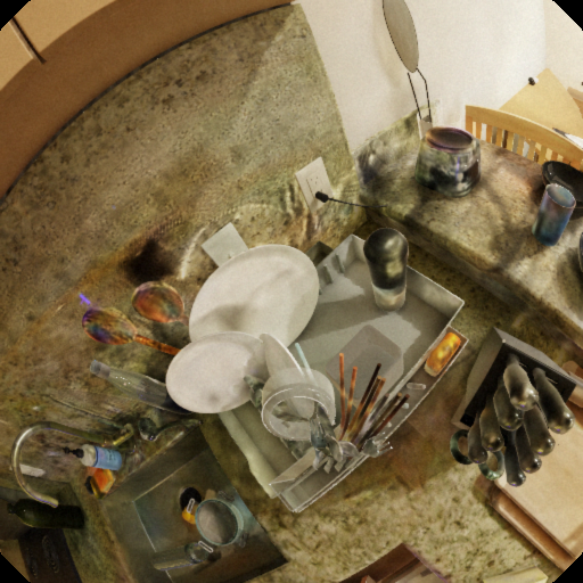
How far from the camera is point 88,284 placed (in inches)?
14.83

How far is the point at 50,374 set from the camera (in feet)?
1.292

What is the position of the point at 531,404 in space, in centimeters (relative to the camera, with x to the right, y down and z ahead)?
(19.5, 9.2, 14.3)

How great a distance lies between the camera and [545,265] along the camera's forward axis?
1.177 ft

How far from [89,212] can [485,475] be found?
643mm

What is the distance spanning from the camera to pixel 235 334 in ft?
1.375

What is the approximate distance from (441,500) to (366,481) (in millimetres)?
149

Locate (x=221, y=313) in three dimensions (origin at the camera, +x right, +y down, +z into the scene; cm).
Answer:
(-12.0, 3.8, 45.0)

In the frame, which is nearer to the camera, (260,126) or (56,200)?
(56,200)

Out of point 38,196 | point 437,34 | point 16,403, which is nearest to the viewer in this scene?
point 38,196

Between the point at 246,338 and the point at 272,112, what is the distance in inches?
15.72

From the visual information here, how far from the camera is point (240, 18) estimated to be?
27.5 centimetres

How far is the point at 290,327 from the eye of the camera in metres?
0.562

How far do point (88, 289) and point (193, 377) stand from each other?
0.247m

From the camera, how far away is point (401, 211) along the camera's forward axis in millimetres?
559

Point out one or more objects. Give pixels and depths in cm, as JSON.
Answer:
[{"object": "white plate", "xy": [214, 375], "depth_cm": 45.9}, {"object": "larger wooden cutting board", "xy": [497, 498], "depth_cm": 27.0}, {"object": "blue cup", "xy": [552, 210], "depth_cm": 31.5}, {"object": "faucet", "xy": [27, 432], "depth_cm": 32.1}]

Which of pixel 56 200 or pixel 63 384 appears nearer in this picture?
pixel 56 200

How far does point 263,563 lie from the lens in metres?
0.442
